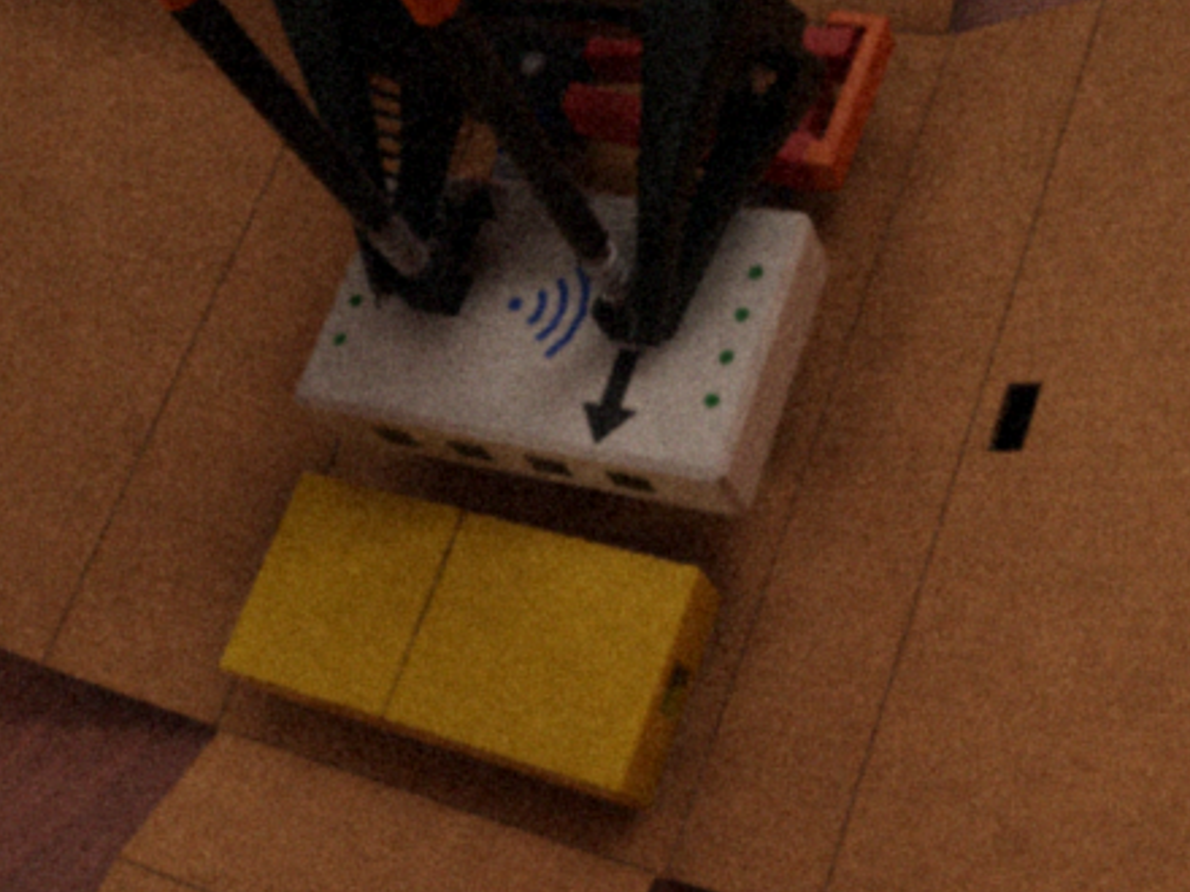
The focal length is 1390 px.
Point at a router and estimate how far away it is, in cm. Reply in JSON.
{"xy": [509, 277], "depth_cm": 36.9}
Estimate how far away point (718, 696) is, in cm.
36.8
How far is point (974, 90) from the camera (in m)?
0.400
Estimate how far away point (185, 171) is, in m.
0.443
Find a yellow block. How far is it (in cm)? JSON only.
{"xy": [596, 620], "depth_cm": 35.8}
